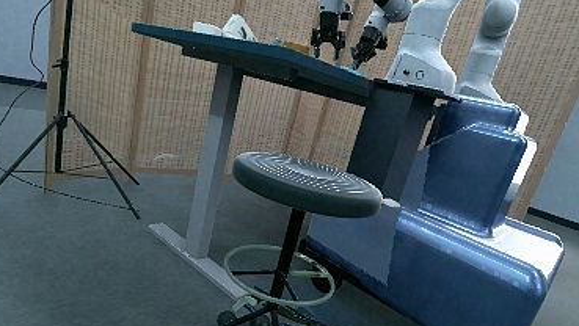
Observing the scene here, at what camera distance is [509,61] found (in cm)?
216.5

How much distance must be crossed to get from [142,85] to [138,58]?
0.127 metres

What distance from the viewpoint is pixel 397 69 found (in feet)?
3.584

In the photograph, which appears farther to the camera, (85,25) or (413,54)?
(85,25)

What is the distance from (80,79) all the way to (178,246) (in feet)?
2.801

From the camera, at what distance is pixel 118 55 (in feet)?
5.646

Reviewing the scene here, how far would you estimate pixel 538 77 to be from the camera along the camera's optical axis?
2.038m

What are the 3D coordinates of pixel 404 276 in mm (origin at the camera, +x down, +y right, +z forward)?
(332, 330, 1044)

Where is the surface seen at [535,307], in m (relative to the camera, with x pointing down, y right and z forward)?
(0.340, 0.572, 0.840)

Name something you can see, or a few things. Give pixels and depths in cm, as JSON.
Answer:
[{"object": "light stand", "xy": [65, 63], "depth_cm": 142.1}, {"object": "stool", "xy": [325, 199], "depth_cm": 66.6}]

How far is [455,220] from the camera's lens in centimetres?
113.7

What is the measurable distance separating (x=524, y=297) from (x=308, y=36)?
1836 mm

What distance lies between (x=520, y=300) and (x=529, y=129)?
149.1cm

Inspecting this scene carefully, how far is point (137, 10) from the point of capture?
69.02 inches

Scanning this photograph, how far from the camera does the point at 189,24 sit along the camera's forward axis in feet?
6.407

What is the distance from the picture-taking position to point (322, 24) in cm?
140.2

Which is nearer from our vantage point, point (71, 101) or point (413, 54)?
point (413, 54)

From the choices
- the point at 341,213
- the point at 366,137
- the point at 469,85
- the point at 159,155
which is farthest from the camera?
the point at 159,155
